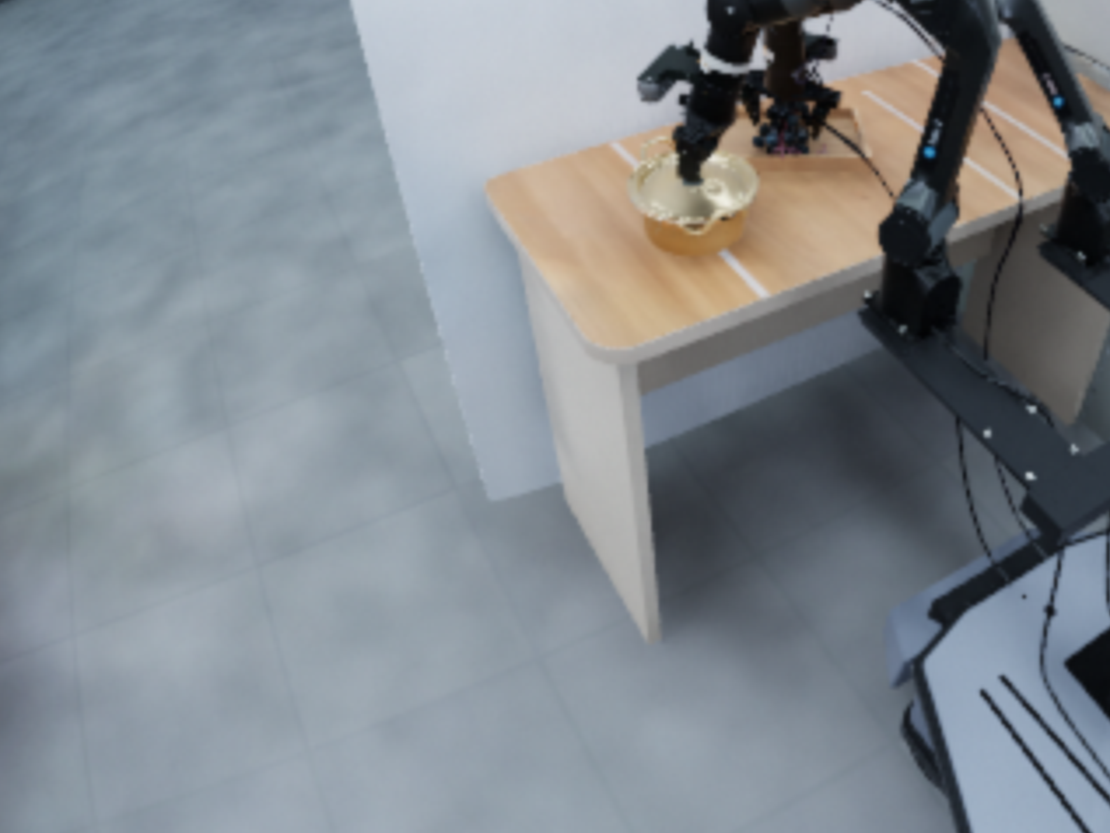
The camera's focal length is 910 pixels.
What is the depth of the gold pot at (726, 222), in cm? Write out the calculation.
True size ≈ 12.8 cm
Edges: (645, 228), (745, 225)
Size in pixels = √((745 − 645)² + (228 − 225)²) = 100 px
Depth = focal length × true size / size in pixels = 910 × 12.8 / 100 = 116.5 cm
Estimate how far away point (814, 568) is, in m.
1.640
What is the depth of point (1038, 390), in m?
1.884
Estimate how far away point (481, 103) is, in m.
1.271
